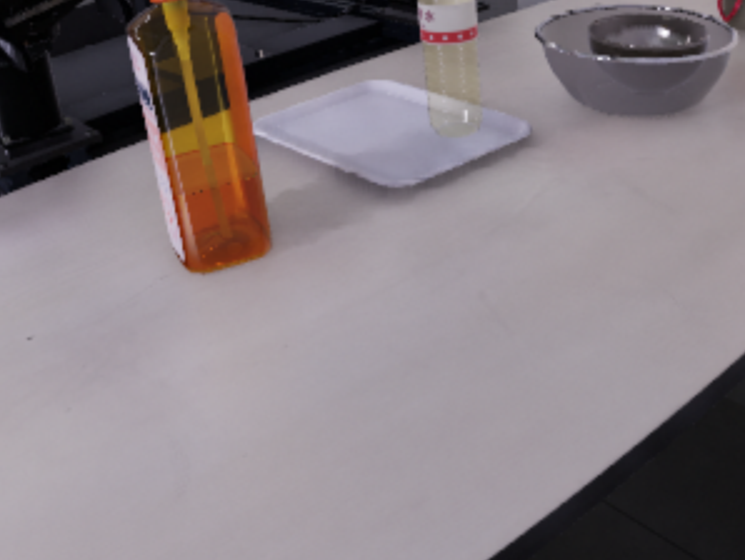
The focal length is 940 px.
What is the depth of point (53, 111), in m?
0.987
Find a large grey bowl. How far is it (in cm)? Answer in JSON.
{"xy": [676, 91], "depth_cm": 83.5}
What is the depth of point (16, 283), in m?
0.788
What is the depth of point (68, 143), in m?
0.993
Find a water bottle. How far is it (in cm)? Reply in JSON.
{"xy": [438, 13], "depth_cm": 83.6}
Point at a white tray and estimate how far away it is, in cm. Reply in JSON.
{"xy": [403, 153], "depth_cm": 88.7}
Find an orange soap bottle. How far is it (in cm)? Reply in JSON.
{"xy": [206, 118], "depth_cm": 68.2}
